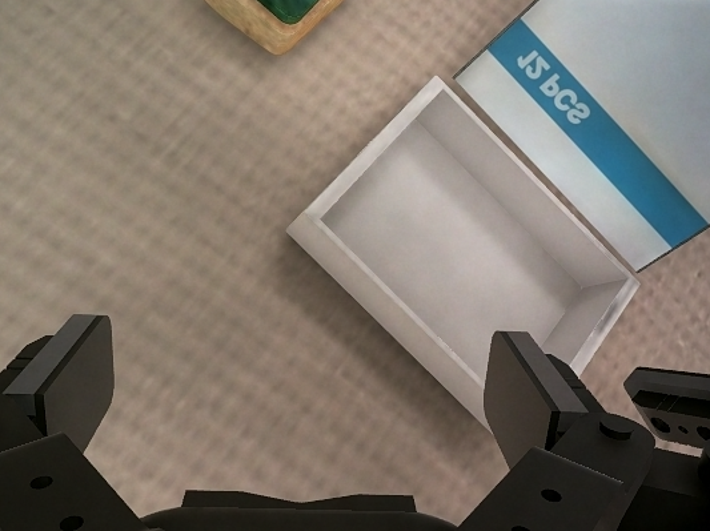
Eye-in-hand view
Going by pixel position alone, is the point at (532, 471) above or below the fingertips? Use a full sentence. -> The point at (532, 471) appears below the fingertips in the photo.
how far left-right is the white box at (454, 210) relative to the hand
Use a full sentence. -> The lateral move that lines the hand up with the white box at (454, 210) is 71 mm right.
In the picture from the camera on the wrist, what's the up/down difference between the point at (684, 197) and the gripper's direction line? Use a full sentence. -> Relative to where the jaws point in the wrist view, the point at (684, 197) is 6 mm up.
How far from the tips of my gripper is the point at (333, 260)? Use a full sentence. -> The Euclidean distance from the gripper fingertips to the point at (333, 260) is 124 mm.
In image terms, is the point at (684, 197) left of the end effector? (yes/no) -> No
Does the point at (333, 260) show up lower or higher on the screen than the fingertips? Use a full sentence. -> In the picture, the point at (333, 260) appears higher than the fingertips.
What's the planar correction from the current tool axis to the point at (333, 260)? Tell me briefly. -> The gripper should go 11 mm right and 18 mm down.
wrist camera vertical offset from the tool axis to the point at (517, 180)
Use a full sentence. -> Looking through the wrist camera, the vertical separation between the gripper's forward line and the point at (517, 180) is 10 mm up.
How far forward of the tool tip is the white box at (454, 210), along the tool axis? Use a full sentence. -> Counting only the direction the gripper points, the white box at (454, 210) is ahead of the jaw tips by 166 mm.
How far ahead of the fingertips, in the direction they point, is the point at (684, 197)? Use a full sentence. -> The gripper's remaining advance to be level with the point at (684, 197) is 130 mm.
